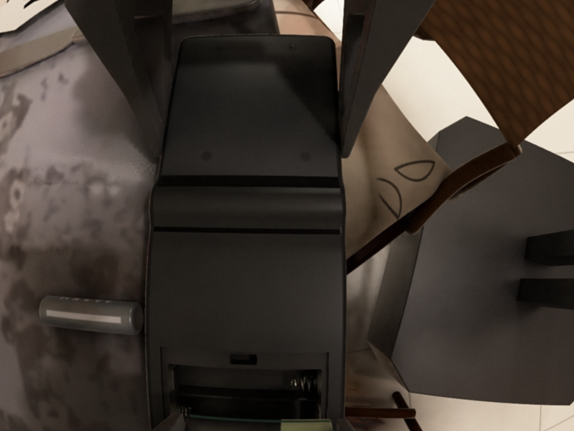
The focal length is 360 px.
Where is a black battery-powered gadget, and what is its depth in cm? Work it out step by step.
Position in the image: (255, 260)
Edge pixels: (149, 232), (345, 232)
Size in the image = 345 − 149 = 196 px
Actual size ≈ 7.4 cm
Distance from the camera = focal length × actual size / size in the image = 360 × 7.4 / 196 = 13.6 cm
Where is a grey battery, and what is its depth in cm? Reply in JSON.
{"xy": [80, 308], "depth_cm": 13.1}
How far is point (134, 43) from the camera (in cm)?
10.8
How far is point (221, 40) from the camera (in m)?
0.154
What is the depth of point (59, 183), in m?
0.153
